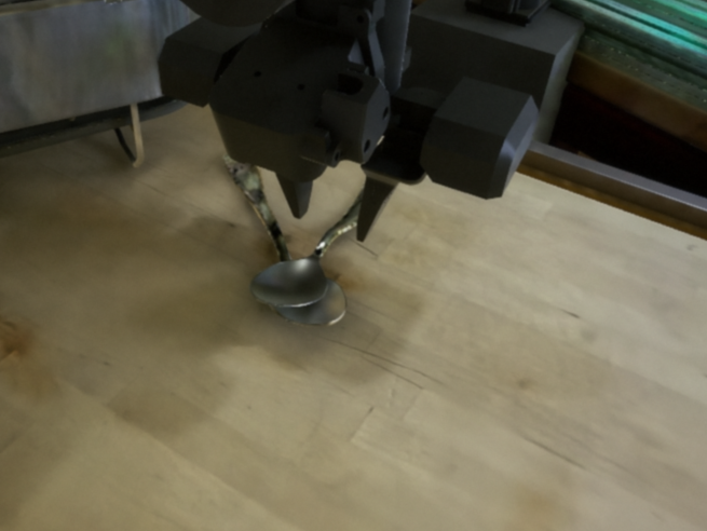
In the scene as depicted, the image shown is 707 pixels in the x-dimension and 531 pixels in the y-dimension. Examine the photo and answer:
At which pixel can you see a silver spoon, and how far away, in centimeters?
(282, 288), 36.6 centimeters

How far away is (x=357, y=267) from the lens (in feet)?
1.299

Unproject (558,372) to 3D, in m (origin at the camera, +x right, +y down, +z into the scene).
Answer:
(0.105, 0.055, 0.347)

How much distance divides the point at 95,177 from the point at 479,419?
11.44 inches

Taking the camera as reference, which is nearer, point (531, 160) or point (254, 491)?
point (254, 491)

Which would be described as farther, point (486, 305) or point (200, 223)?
point (200, 223)

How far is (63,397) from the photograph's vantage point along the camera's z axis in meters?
0.314

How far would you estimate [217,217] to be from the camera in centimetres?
42.1

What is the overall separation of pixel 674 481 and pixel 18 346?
1.042 ft

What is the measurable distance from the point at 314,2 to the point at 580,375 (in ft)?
0.725

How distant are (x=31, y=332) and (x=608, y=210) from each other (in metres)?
0.358

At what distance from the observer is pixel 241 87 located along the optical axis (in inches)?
10.75

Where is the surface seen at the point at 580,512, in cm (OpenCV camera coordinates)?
(9.7, 10.6, 29.1)

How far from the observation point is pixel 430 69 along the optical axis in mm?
646

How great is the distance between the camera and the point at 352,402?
1.064 ft

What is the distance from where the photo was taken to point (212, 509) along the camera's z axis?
278mm

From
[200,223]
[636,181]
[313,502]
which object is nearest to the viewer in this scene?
[313,502]

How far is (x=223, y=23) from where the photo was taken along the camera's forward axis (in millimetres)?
221
